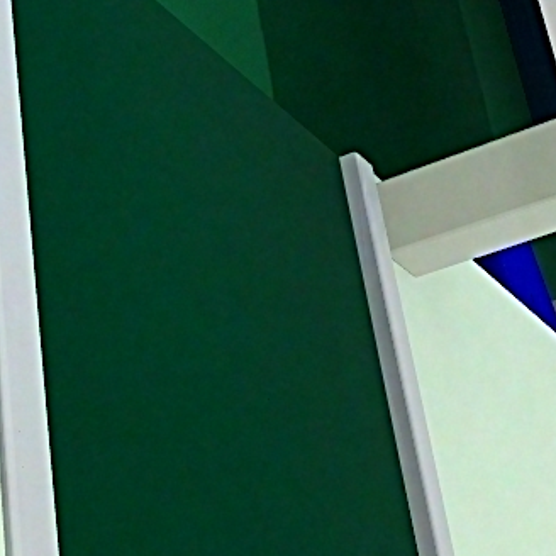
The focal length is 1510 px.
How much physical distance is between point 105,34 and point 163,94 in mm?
41

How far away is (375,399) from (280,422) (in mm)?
114

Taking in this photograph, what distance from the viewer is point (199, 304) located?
21.77 inches

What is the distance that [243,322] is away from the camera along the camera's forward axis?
58.4 centimetres

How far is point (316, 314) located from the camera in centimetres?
65.8

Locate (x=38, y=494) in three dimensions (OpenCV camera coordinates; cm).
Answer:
(-6.3, 5.7, 40.1)

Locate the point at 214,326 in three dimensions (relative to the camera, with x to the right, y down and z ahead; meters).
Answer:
(-0.023, 0.018, 0.559)

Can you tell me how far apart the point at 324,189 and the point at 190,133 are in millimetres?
139

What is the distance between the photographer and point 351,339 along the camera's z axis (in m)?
0.69

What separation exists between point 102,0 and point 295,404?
176 mm

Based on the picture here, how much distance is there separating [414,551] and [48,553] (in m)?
0.31

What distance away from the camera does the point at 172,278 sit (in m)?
0.54

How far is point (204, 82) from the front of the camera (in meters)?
0.63

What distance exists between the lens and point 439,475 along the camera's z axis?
721 millimetres

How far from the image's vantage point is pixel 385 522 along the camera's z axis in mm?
654

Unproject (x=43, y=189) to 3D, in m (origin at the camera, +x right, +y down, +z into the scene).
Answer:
(-0.074, -0.028, 0.474)

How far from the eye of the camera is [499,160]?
2.425 feet
